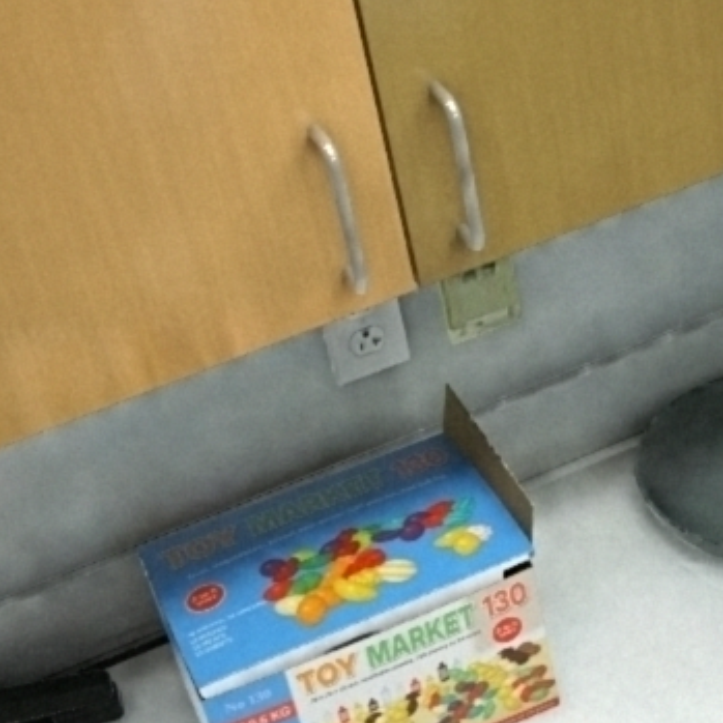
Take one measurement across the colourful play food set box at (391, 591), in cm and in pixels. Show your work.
Real size ≈ 29.2 cm
Edges: (184, 681), (532, 531)
Size in the image = √((532 - 184)² + (681 - 531)²) = 379 px
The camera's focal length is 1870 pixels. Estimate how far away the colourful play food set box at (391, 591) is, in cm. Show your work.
Distance = focal length · real size / size in the image = 1870 · 29.2 / 379 = 144.1 cm
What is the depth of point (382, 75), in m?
1.10
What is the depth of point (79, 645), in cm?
167.2
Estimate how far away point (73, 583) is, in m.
1.63
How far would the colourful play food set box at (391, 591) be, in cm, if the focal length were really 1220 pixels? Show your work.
Distance = focal length · real size / size in the image = 1220 · 29.2 / 379 = 94.0 cm
